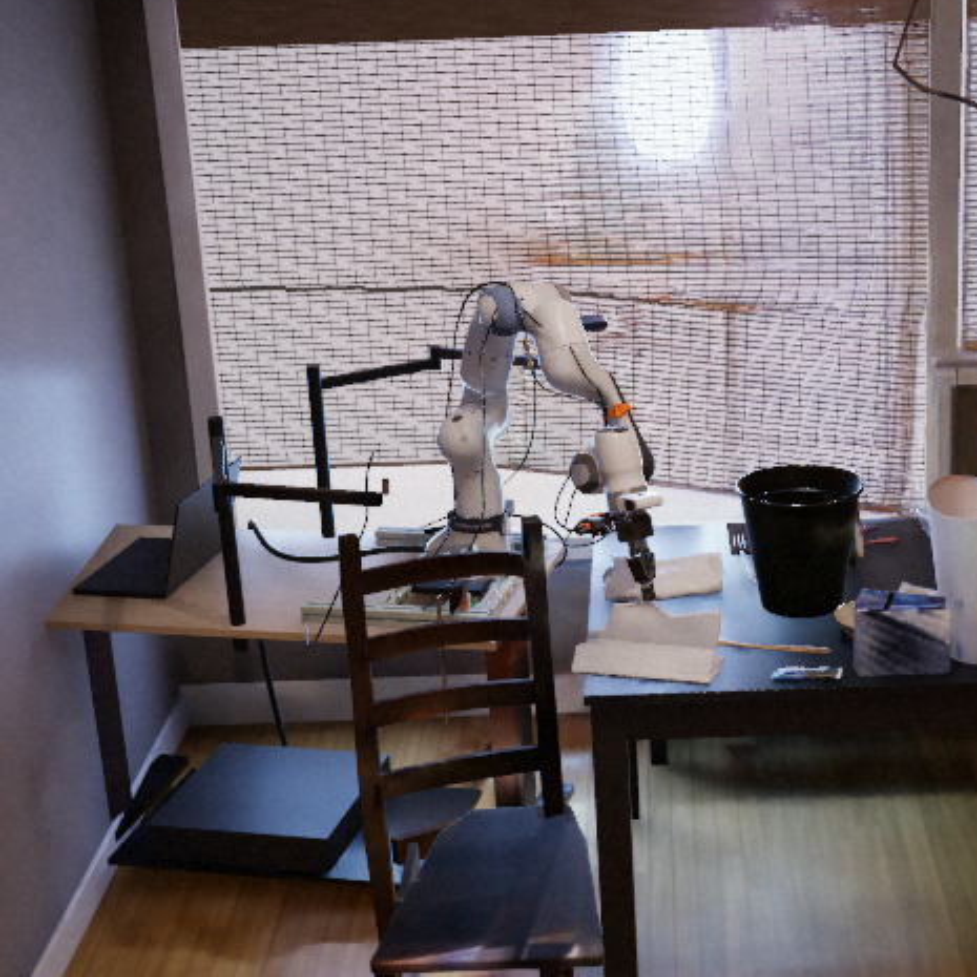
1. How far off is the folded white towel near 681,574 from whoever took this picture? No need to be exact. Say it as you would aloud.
Fourteen feet
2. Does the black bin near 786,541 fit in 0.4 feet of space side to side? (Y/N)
N
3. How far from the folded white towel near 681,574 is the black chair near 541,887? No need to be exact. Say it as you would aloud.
Three feet
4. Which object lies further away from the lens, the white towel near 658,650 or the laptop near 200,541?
The laptop
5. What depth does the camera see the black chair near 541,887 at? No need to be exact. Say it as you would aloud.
Twelve feet
